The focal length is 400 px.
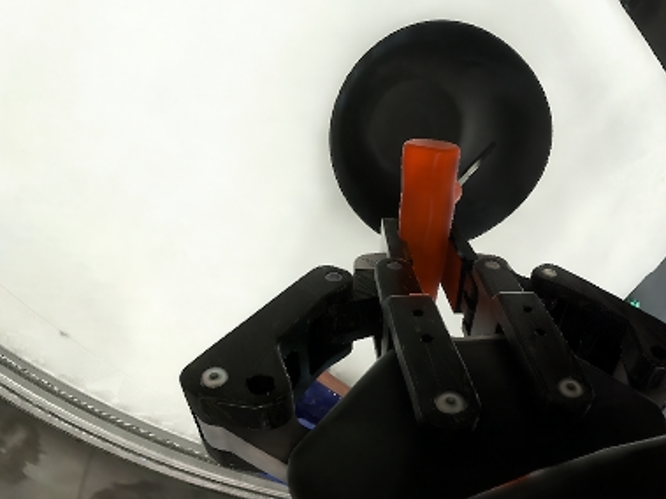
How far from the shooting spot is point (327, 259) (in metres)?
0.37

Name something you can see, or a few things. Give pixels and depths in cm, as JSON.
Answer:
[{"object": "orange hex key", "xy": [422, 180], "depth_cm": 12.8}]

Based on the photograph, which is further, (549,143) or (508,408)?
(549,143)

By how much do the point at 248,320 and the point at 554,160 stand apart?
385 mm

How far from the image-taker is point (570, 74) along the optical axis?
0.31 meters

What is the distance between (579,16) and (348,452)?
1.322ft

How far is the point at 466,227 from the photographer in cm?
31.6

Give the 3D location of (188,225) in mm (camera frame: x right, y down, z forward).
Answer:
(-125, -20, 330)

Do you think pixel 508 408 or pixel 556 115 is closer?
pixel 508 408

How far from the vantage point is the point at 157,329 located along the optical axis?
0.37 meters

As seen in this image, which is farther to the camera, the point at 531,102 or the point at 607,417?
the point at 531,102

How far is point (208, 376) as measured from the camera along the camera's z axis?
7.6cm

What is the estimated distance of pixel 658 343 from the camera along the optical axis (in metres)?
0.08

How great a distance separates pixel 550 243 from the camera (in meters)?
0.41

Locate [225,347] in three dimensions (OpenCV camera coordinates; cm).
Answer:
(-2.4, 2.2, 8.5)

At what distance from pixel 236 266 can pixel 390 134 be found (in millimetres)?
178

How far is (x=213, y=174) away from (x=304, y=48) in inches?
4.96

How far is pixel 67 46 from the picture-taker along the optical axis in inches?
9.67
